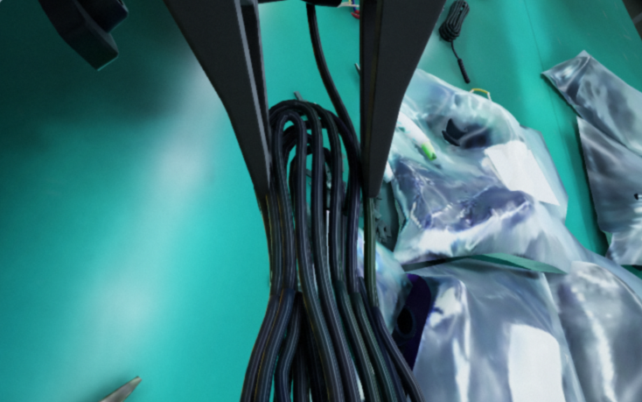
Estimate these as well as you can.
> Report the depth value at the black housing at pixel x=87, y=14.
about 7.4 in
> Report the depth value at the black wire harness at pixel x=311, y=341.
about 4.9 in
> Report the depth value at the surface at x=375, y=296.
about 5.4 in
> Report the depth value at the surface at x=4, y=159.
about 10.5 in
